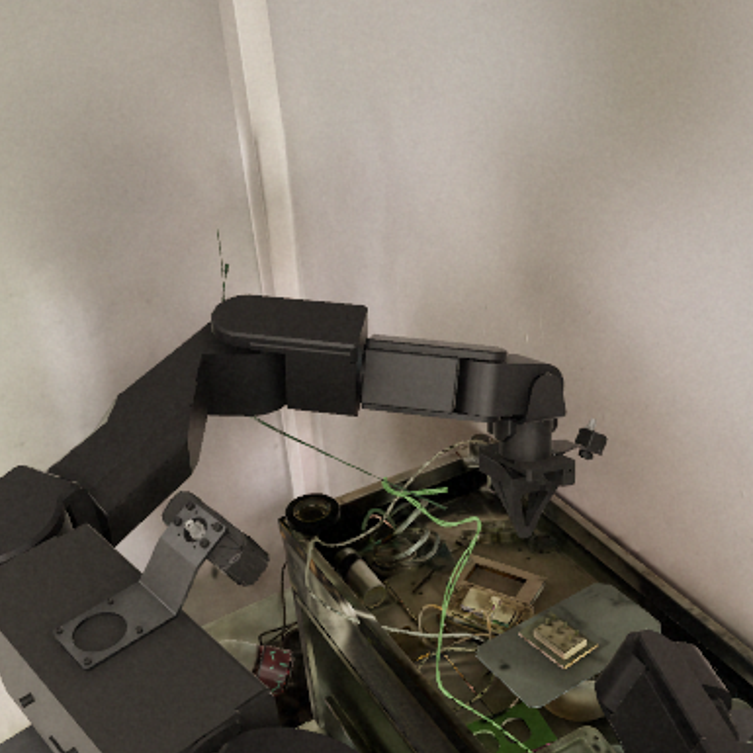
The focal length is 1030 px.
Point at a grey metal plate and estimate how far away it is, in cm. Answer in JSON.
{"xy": [617, 611], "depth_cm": 120.2}
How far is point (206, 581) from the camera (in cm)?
238.0
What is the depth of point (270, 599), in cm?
224.9
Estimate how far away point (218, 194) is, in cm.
194.3
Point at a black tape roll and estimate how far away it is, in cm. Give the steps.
Pixel: (335, 513)
Endpoints: (286, 513), (340, 513)
Size in pixels = 340 − 286 = 54 px
Real size ≈ 7.4 cm
Distance from the camera = focal length × real size / size in pixels = 1030 × 7.4 / 54 = 141.1 cm
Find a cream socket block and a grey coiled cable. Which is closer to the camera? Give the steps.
Cream socket block: pixel (546, 630), depth ≈ 116.9 cm
Grey coiled cable: pixel (388, 554), depth ≈ 143.8 cm
Depths: 116.9 < 143.8
Answer: cream socket block
